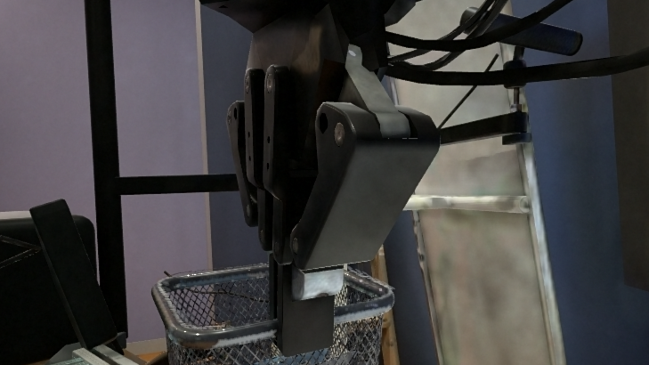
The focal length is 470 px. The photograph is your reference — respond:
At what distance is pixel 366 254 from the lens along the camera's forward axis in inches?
5.98

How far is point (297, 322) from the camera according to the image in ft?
0.579

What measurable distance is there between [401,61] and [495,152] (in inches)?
16.21

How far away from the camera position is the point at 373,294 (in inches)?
8.76

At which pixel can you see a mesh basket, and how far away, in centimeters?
(181, 328), 17.5 centimeters

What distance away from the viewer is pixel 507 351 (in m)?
0.744

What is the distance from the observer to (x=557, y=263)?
916 mm

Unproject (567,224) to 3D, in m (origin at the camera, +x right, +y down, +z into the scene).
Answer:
(0.488, 0.084, 0.890)

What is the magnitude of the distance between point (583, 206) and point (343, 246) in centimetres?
86.3

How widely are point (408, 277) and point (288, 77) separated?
1.494 metres

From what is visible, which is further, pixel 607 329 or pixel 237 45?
pixel 237 45

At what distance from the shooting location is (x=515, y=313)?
702 millimetres

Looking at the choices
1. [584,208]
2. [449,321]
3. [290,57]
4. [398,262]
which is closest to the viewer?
[290,57]

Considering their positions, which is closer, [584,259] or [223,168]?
[584,259]

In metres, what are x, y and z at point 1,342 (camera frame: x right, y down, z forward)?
(-0.430, 0.215, 0.655)

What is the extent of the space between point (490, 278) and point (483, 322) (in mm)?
99

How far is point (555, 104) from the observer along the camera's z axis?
919 mm

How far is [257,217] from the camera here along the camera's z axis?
194mm
